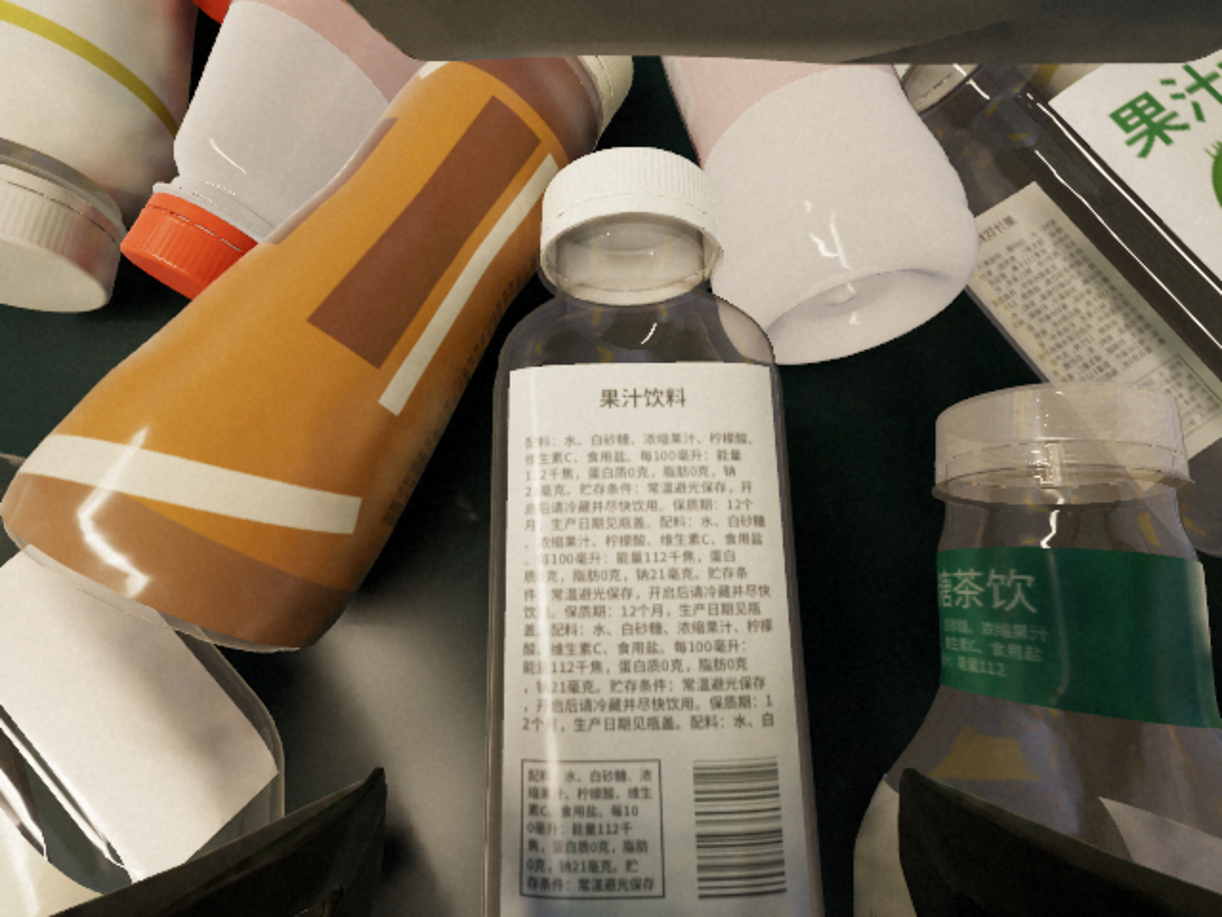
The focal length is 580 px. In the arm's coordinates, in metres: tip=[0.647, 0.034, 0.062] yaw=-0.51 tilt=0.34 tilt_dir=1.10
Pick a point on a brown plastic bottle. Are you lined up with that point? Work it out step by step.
Brown plastic bottle: pixel (207, 528)
Going straight down, the gripper lands at: (634, 738)
Gap right in the image ≈ -0.069 m
Gap up in the image ≈ 0.043 m
Image right, in the arm's axes = (cos(yaw), sin(yaw)) = (cos(-0.51), sin(-0.51)) = (0.873, -0.488)
Image up, in the arm's axes = (-sin(yaw), cos(yaw)) = (0.488, 0.873)
Move = gap right × image right + gap up × image up = -0.069 × (0.873, -0.488) + 0.043 × (0.488, 0.873) = (-0.039, 0.071) m
Target = tip + move = (0.647, 0.034) + (-0.039, 0.071) = (0.608, 0.105) m
Length of the move = √((-0.039)² + 0.071²) = 0.081 m
Lined up (within 0.02 m)? 0.081 ≥ 0.02, so no
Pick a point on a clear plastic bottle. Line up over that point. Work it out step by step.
Clear plastic bottle: pixel (659, 575)
Going straight down, the gripper lands at: (634, 738)
Gap right in the image ≈ 0.003 m
Gap up in the image ≈ 0.035 m
Image right, in the arm's axes = (cos(yaw), sin(yaw)) = (cos(-0.51), sin(-0.51)) = (0.873, -0.488)
Image up, in the arm's axes = (-sin(yaw), cos(yaw)) = (0.488, 0.873)
Move = gap right × image right + gap up × image up = 0.003 × (0.873, -0.488) + 0.035 × (0.488, 0.873) = (0.020, 0.029) m
Target = tip + move = (0.647, 0.034) + (0.020, 0.029) = (0.667, 0.063) m
Length of the move = √(0.020² + 0.029²) = 0.035 m
Lined up to begin with (within 0.02 m)? 0.035 ≥ 0.02, so no
